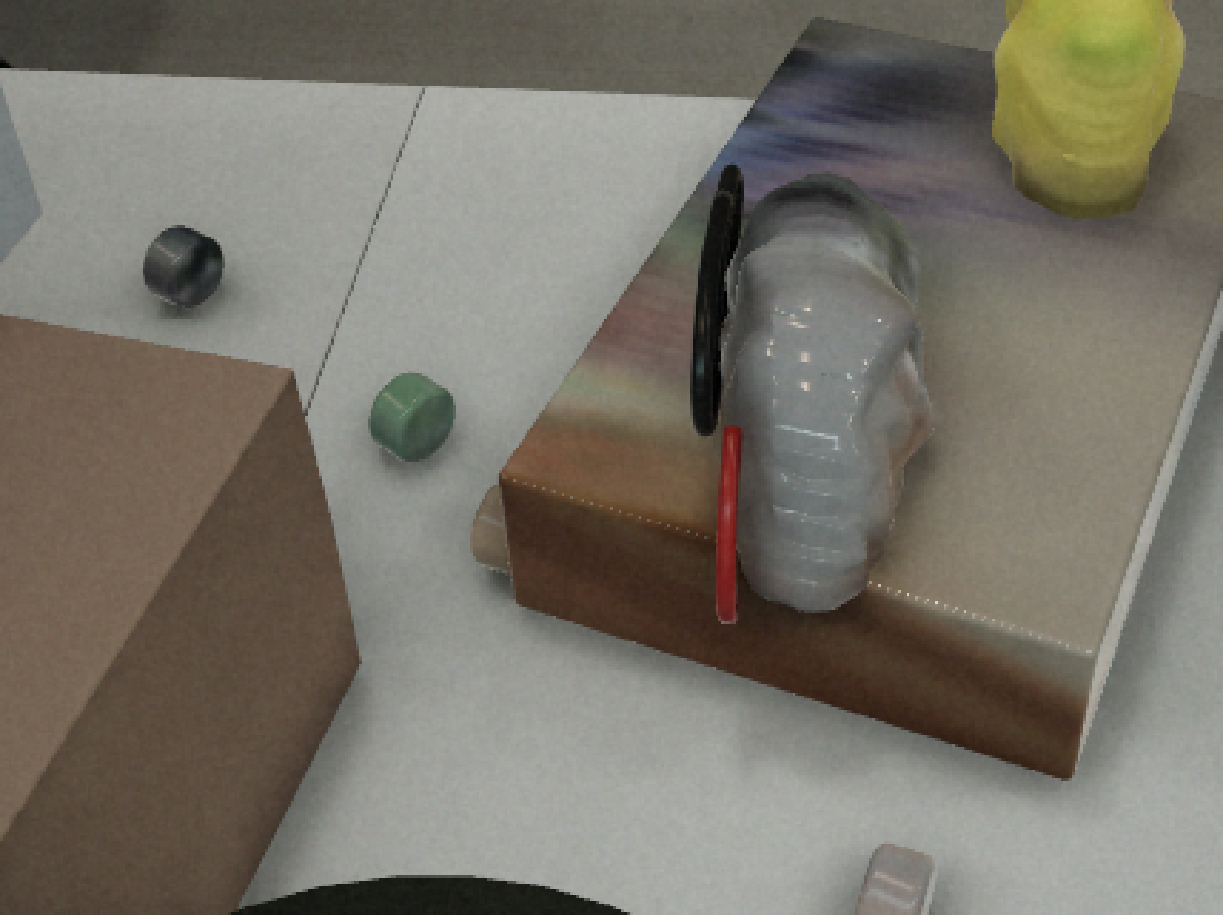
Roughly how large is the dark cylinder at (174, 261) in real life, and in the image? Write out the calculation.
Actual span ~ 2.2 cm
Endpoints: (148, 249), (219, 284)
Span in pixels = sqrt((219 - 148)**2 + (284 - 249)**2) = 79 px
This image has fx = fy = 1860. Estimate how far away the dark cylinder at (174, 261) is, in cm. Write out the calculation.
Distance from the camera = focal length * actual span / span in pixels = 1860 * 2.2 / 79 = 51.8 cm
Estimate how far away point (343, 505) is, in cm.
45.7
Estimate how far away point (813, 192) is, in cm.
41.1
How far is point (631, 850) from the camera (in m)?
0.384
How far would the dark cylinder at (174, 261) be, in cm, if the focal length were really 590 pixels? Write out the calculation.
Distance from the camera = focal length * actual span / span in pixels = 590 * 2.2 / 79 = 16.4 cm
